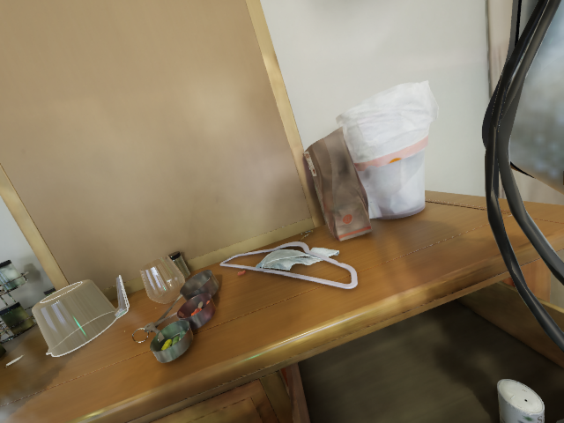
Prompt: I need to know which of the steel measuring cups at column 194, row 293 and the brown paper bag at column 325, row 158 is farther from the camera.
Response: The brown paper bag

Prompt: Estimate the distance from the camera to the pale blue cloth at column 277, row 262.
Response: Approx. 505 millimetres

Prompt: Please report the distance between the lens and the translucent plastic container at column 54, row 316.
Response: Approx. 418 millimetres

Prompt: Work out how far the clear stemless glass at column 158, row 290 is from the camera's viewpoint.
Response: Approx. 468 millimetres

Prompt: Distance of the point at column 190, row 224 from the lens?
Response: Approx. 628 millimetres

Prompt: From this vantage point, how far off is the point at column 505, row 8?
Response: Approx. 680 millimetres

